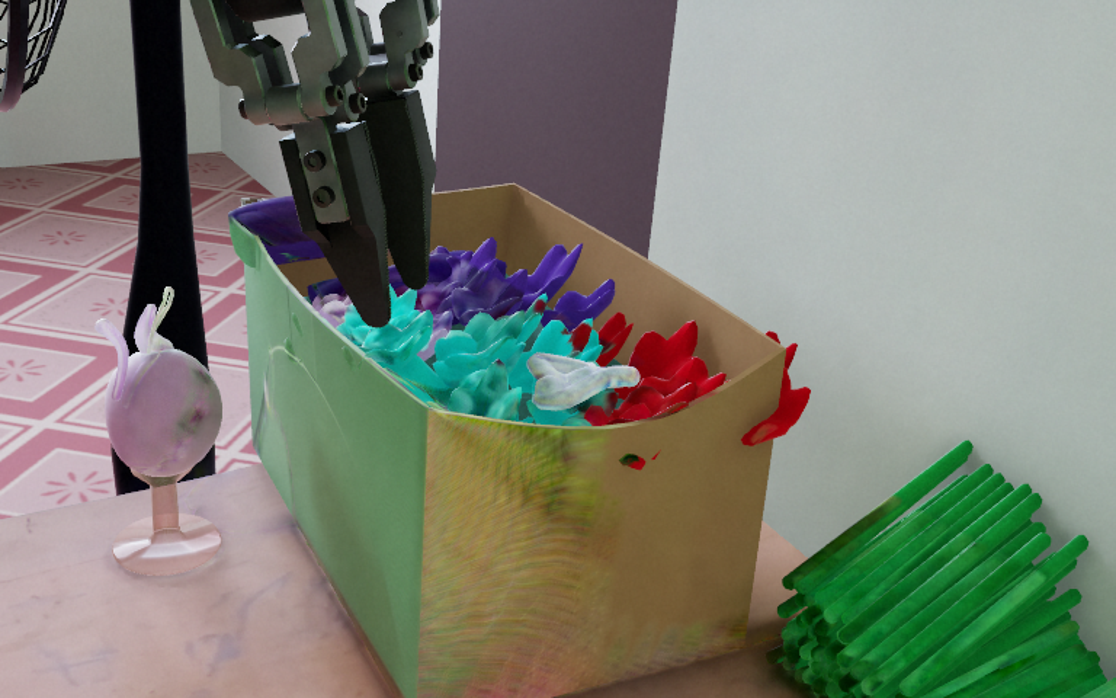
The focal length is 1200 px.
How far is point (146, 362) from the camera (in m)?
0.527
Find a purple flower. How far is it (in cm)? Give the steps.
Position in the image: (481, 256)
Edges: (421, 300), (495, 255)
Span in pixels = sqrt((495 - 421)**2 + (300 - 255)**2) = 87 px
Actual span ~ 4.1 cm
Depth = focal length * actual span / span in pixels = 1200 * 4.1 / 87 = 56.6 cm
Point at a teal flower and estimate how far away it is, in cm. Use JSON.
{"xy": [390, 345], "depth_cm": 47.4}
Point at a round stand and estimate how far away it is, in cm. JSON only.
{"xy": [154, 544], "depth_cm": 56.7}
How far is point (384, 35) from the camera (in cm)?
35.7
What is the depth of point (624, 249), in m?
0.605
